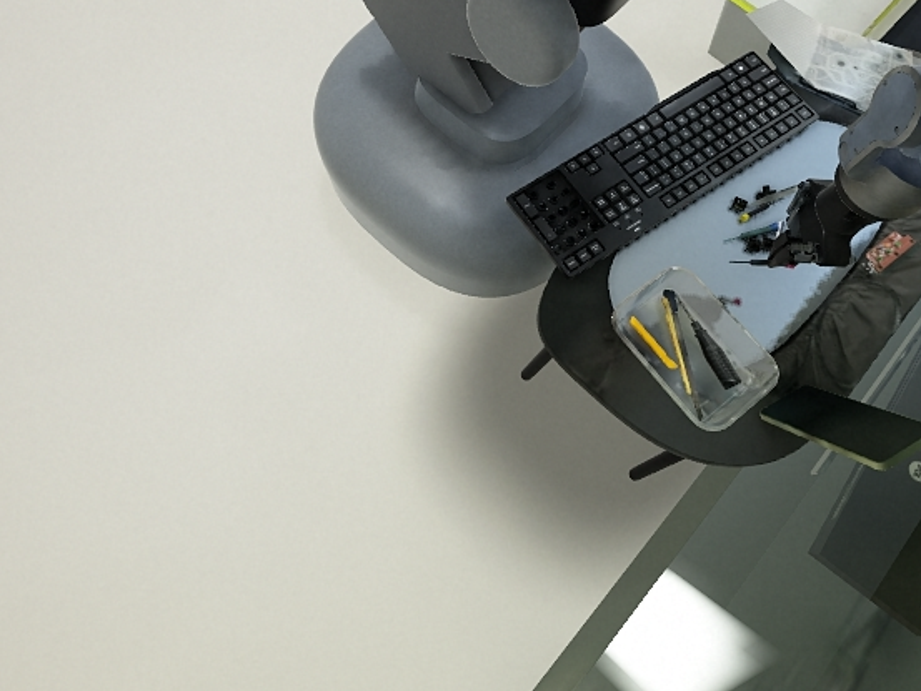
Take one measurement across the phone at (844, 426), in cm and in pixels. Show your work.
Physical size ≈ 16.1 cm
Opposite edges: (771, 402), (915, 451)
Apparent size = √((915 − 771)² + (451 − 402)²) = 152 px
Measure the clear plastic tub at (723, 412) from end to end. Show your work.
Physical size ≈ 17.3 cm
Opposite edges: (642, 285), (749, 409)
Apparent size = √((749 − 642)² + (409 − 285)²) = 164 px
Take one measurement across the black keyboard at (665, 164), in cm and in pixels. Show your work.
Physical size ≈ 13.5 cm
Opposite edges: (636, 118), (690, 202)
Apparent size = √((690 − 636)² + (202 − 118)²) = 100 px
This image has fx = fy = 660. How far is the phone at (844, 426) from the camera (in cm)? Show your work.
Depth = focal length × physical size ÷ apparent size = 660 × 16.1 ÷ 152 = 69.9 cm
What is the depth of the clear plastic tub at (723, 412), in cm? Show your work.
Depth = focal length × physical size ÷ apparent size = 660 × 17.3 ÷ 164 = 69.6 cm
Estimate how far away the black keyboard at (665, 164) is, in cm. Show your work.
Depth = focal length × physical size ÷ apparent size = 660 × 13.5 ÷ 100 = 89.1 cm
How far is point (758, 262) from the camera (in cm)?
74.7
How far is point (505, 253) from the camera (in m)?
1.036
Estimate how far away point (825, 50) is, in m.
0.924
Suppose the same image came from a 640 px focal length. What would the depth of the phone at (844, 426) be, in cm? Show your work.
Depth = focal length × physical size ÷ apparent size = 640 × 16.1 ÷ 152 = 67.8 cm
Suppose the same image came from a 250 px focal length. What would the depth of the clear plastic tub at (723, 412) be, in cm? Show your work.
Depth = focal length × physical size ÷ apparent size = 250 × 17.3 ÷ 164 = 26.4 cm
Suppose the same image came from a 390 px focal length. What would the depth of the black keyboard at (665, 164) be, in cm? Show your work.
Depth = focal length × physical size ÷ apparent size = 390 × 13.5 ÷ 100 = 52.6 cm
